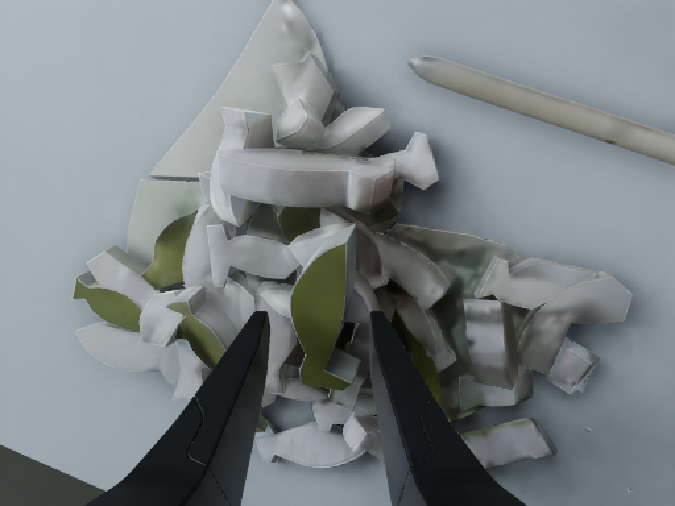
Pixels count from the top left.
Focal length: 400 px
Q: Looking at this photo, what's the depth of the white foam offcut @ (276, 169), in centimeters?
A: 12.7 centimeters.
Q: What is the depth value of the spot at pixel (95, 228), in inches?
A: 7.6 inches.
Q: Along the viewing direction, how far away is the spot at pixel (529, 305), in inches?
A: 6.2 inches.
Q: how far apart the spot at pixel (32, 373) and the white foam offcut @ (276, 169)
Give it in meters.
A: 0.203 meters.
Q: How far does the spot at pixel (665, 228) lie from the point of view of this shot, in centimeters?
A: 15.3 centimeters.
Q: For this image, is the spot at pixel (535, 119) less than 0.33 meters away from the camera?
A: Yes.
